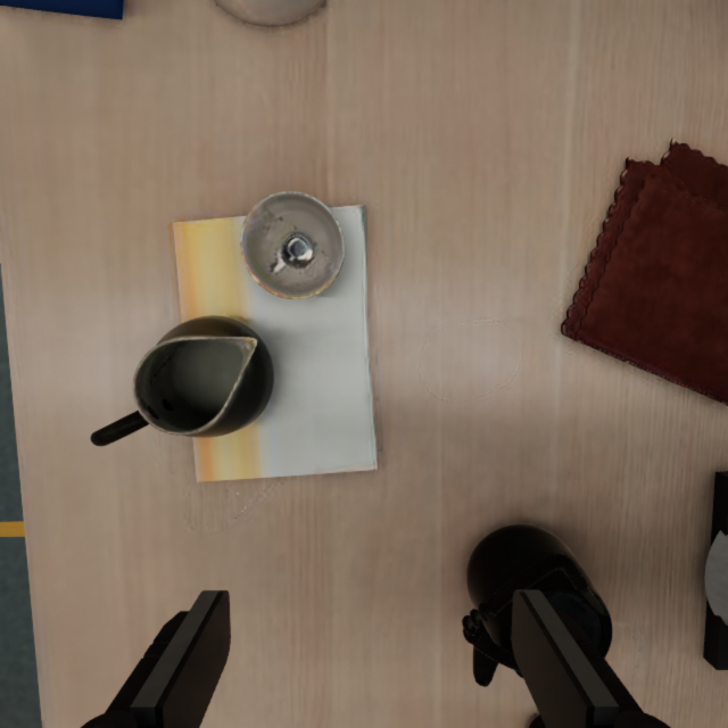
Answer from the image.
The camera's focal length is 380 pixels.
What's the depth to the black teapot at <521, 564>? -> 274 mm
what is distance of the surface at <263, 32> to the camera -> 284 mm
Which of the surface at <230, 38> or the surface at <330, 625> is the shorter distance from the camera? -> the surface at <230, 38>
please estimate depth for the black pitcher at <200, 374> -> 300 mm
Guess how far the small grey bowl at <309, 257> is from the lens. -> 288 mm
